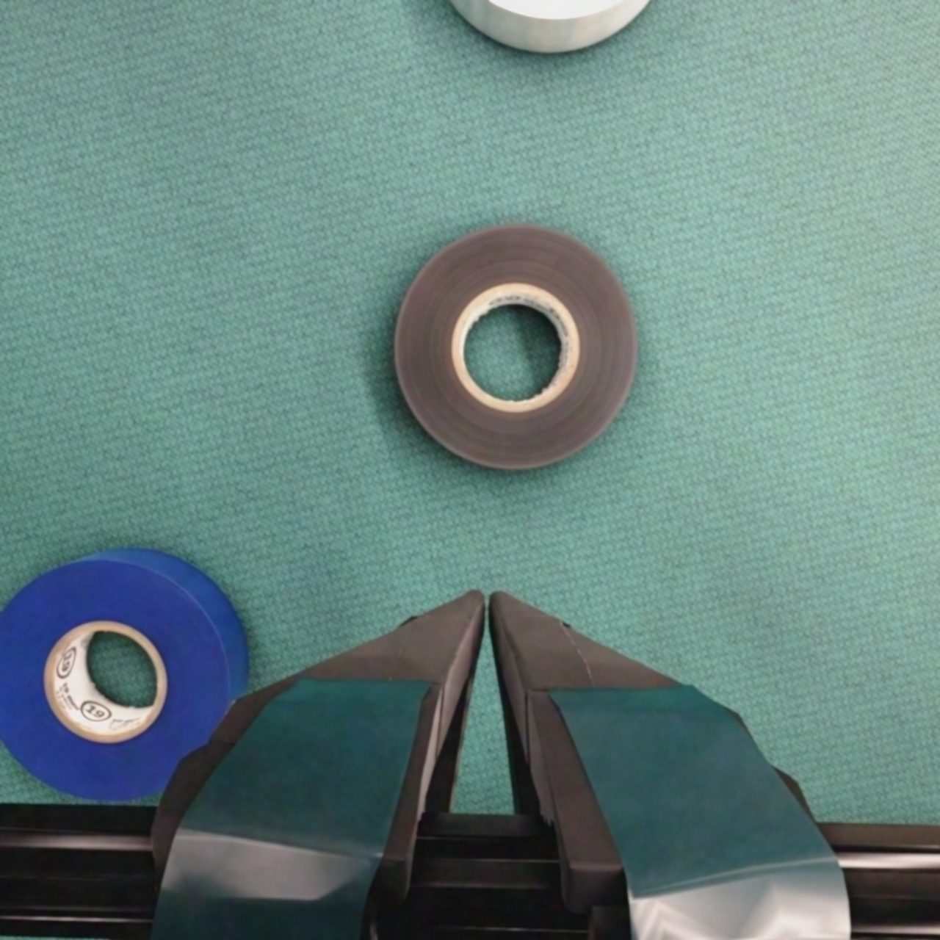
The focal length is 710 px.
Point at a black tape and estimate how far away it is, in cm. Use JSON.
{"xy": [465, 281], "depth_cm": 20.6}
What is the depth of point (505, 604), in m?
0.146
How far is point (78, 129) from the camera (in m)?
0.222
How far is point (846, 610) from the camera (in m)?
0.231
